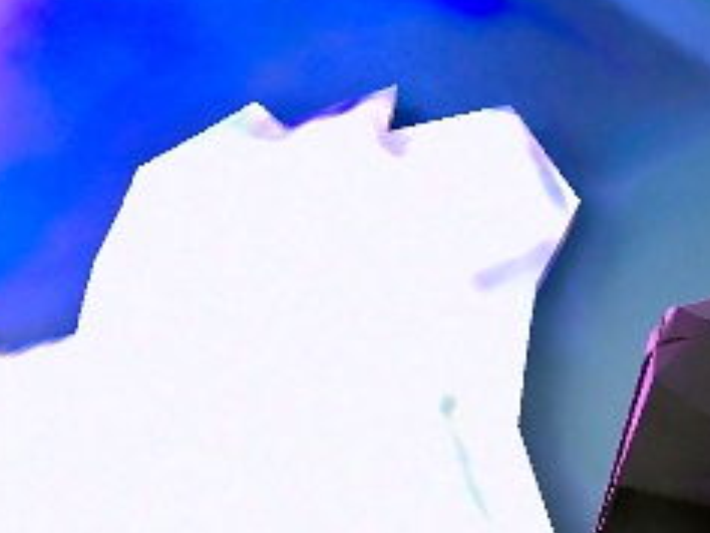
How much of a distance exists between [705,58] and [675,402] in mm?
219

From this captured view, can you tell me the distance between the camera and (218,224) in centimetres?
44.0

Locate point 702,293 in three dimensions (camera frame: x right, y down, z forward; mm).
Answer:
(72, 6, 453)

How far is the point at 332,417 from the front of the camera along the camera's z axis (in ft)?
1.395

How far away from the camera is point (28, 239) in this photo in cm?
46.1

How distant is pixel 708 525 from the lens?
0.924 ft

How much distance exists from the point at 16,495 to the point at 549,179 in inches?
5.06

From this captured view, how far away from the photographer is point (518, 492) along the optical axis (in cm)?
42.5

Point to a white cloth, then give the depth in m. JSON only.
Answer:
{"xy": [356, 477], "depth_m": 0.421}

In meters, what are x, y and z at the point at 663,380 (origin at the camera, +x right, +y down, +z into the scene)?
(0.038, 0.014, 0.267)

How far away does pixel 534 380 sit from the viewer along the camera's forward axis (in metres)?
0.446

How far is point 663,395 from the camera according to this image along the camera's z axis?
26.8 centimetres

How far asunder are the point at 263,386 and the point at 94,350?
3.7 centimetres

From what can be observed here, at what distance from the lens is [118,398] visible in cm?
42.7

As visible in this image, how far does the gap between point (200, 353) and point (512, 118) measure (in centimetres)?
8.7
